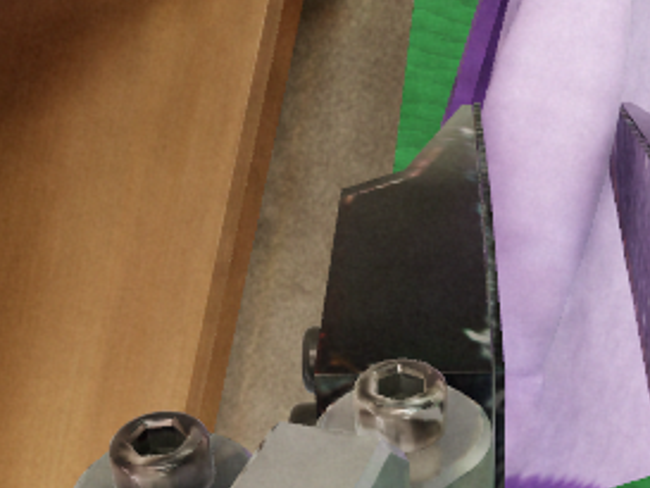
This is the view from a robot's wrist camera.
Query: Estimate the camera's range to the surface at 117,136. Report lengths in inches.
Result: about 16.1 in
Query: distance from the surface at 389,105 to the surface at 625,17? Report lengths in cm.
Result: about 33.4 cm
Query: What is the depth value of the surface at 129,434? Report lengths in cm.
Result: about 6.7 cm
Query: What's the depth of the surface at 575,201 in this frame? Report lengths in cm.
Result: about 11.8 cm
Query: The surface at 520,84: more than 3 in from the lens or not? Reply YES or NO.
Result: YES
